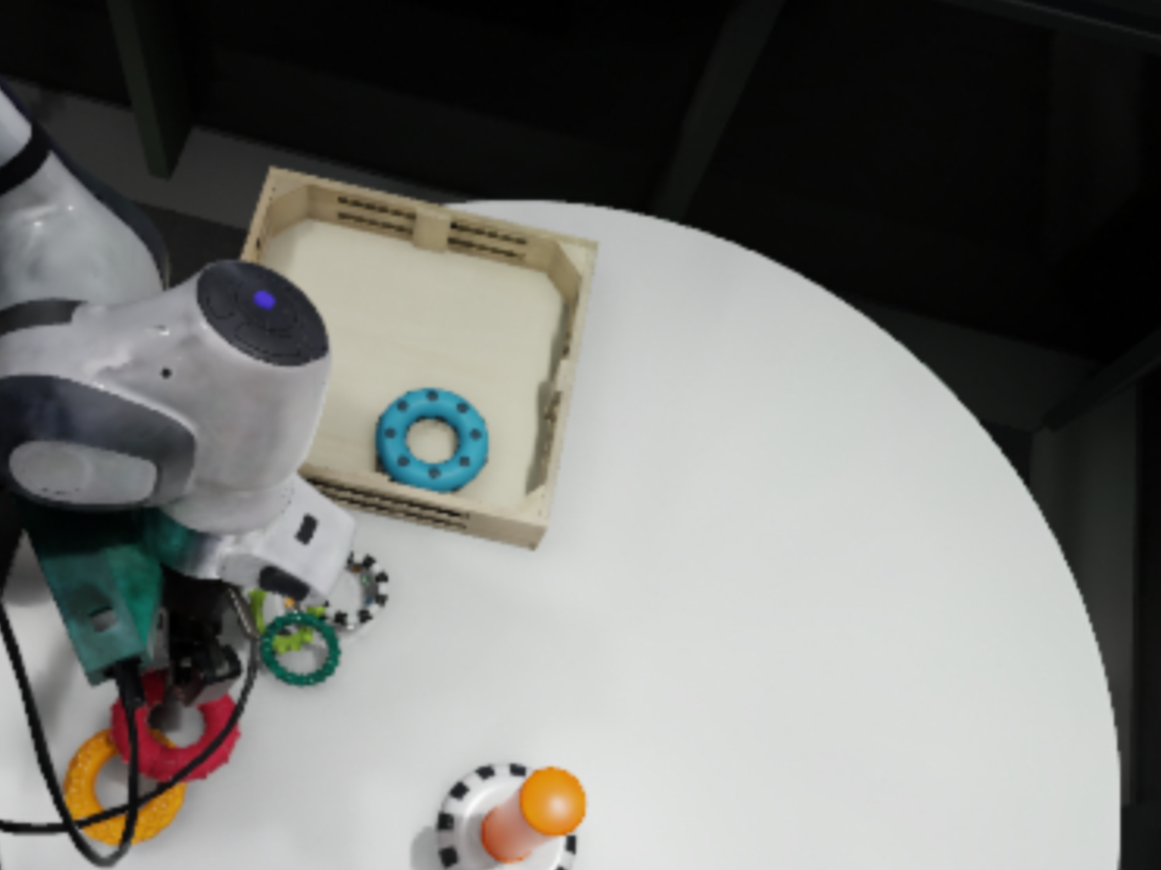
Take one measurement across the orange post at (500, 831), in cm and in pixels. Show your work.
Physical span ~ 10.3 cm
Opposite edges: (438, 817), (575, 849)
Span in pixels = sqrt((575 - 438)**2 + (849 - 817)**2) = 141 px
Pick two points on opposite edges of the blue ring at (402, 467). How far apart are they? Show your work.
Physical span ~ 9.4 cm
Opposite edges: (375, 441), (487, 441)
Span in pixels = 487 - 375 = 112 px
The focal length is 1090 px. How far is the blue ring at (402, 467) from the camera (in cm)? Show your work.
Depth = focal length * physical span / span in pixels = 1090 * 9.4 / 112 = 91.5 cm
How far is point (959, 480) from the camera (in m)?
0.974
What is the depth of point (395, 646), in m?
0.870
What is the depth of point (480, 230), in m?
0.981
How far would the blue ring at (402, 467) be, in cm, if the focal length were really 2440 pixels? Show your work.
Depth = focal length * physical span / span in pixels = 2440 * 9.4 / 112 = 204.8 cm
